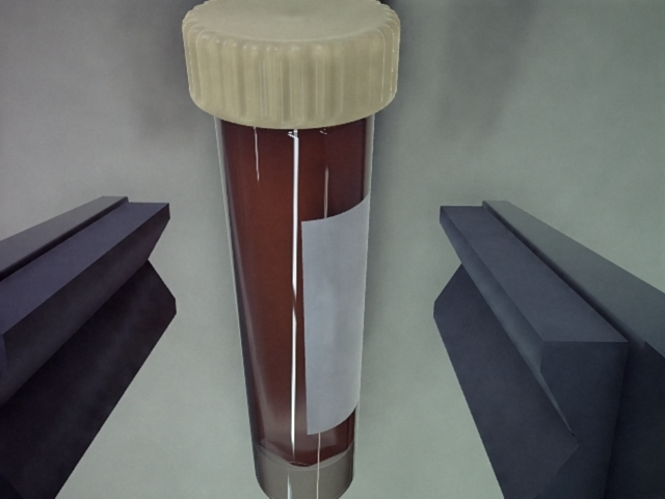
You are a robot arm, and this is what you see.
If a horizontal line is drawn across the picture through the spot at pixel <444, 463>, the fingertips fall above it.
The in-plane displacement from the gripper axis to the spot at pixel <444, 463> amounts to 3.9 centimetres right and 8.2 centimetres down.
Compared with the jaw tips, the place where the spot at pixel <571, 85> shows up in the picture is higher.
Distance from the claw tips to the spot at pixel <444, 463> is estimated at 10.5 centimetres.
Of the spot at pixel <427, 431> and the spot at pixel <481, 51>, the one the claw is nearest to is the spot at pixel <481, 51>.
